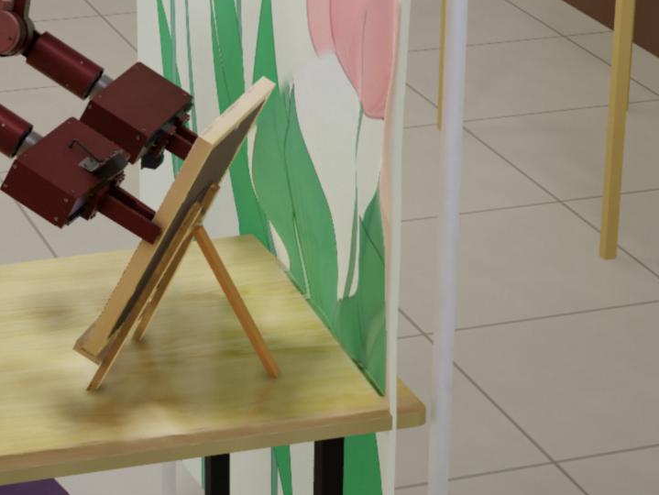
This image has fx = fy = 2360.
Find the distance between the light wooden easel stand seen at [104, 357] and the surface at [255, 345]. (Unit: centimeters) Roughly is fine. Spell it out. Eighteen centimetres
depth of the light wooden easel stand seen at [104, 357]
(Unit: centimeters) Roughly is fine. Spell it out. Two hundred seventy-nine centimetres
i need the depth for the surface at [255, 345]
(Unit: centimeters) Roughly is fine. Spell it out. Two hundred eighty-three centimetres
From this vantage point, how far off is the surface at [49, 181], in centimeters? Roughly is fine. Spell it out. Two hundred sixty centimetres
